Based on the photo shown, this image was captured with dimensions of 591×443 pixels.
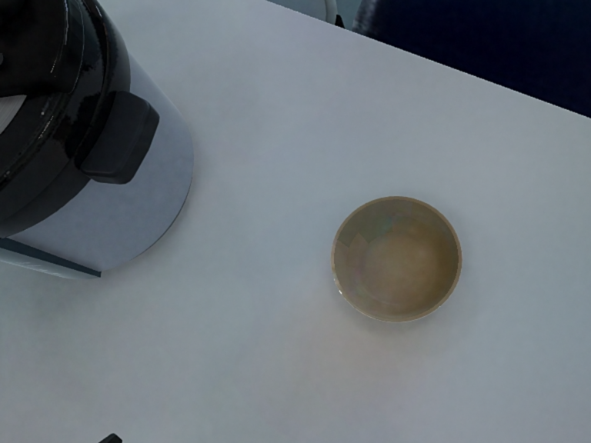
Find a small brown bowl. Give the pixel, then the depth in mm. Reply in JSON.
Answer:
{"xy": [412, 270], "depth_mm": 510}

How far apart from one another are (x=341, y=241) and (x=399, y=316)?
0.291ft

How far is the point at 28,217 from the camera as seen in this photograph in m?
0.410

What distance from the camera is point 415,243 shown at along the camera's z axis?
516 mm

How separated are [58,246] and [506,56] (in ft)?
2.758

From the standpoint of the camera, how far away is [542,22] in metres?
0.848

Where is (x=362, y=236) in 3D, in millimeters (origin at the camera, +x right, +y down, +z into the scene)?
(67, 15, 519)

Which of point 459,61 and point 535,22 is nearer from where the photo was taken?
point 535,22

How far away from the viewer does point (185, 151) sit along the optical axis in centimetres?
56.6

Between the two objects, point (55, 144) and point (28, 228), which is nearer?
point (55, 144)

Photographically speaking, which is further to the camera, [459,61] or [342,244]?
[459,61]

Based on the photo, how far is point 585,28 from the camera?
77.3 cm

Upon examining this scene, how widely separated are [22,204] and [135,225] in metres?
0.143

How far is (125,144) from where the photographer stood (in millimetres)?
404

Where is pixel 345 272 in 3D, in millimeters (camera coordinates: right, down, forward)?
(48, 49, 501)

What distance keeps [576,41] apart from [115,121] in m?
0.727

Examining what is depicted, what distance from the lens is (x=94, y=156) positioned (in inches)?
16.04

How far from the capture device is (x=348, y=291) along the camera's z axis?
48.7cm
